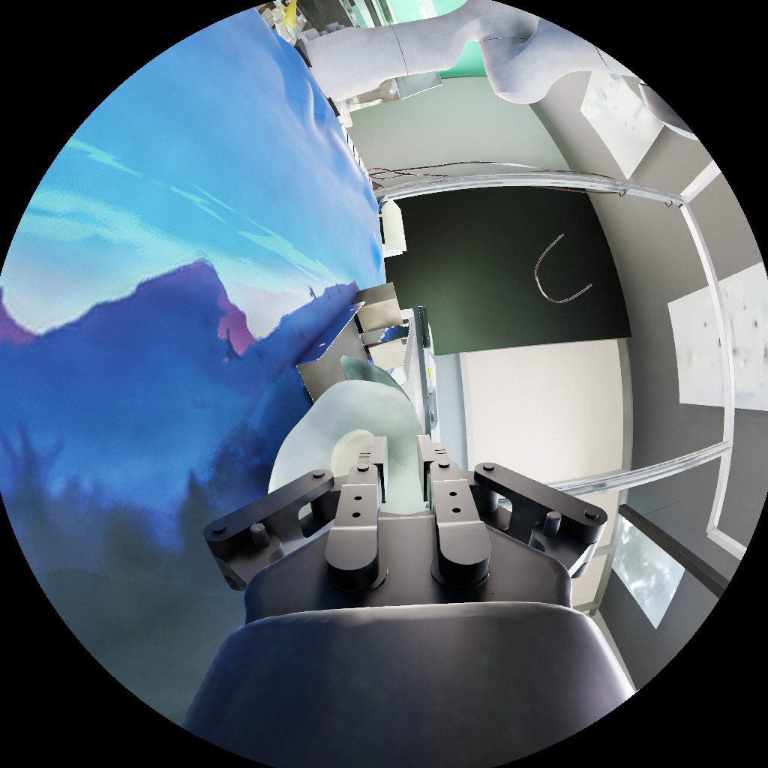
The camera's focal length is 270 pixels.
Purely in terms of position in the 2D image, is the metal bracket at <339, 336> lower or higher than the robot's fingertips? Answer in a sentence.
The metal bracket at <339, 336> is higher in the 2D image.
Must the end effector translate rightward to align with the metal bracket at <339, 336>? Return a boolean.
false
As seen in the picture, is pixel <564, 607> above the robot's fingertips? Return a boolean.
False.
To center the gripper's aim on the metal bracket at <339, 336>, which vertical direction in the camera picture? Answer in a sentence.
Move the hand up.
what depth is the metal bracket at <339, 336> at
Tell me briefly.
32.6 centimetres from the camera.
